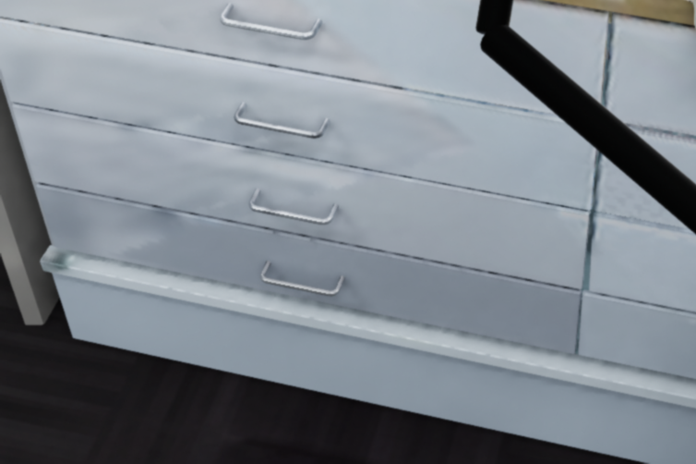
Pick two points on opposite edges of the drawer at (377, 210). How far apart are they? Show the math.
True size ≈ 76.6 cm
Opposite edges: (23, 144), (587, 250)
Apparent size = √((587 − 23)² + (250 − 144)²) = 574 px
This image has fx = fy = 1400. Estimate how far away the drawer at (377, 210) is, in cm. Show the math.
Distance from the camera = focal length × true size ÷ apparent size = 1400 × 76.6 ÷ 574 = 186.8 cm
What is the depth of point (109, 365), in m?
2.166
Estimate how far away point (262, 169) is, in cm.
178.5
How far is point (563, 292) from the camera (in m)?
1.804
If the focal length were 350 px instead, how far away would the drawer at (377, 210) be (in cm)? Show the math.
Distance from the camera = focal length × true size ÷ apparent size = 350 × 76.6 ÷ 574 = 46.7 cm
